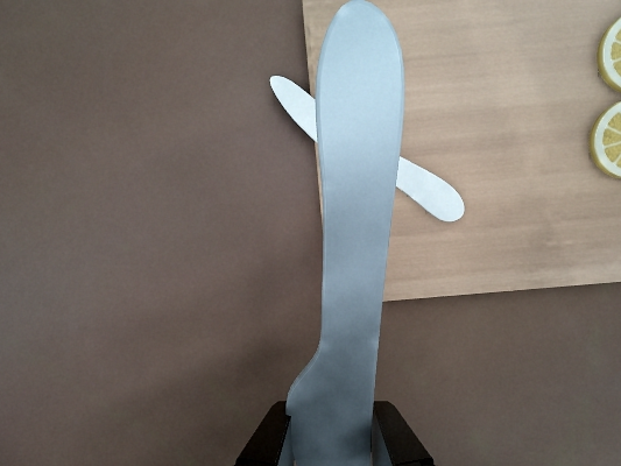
Q: If I'm looking through this camera, how far away is the surface at (183, 305)?
A: 0.279 meters
Q: Guess how far the surface at (198, 155) is from the lens.
A: 0.267 meters
Q: Is the white knife @ (413, 179) at a shallower depth than the grey knife @ (354, 171)?
A: no
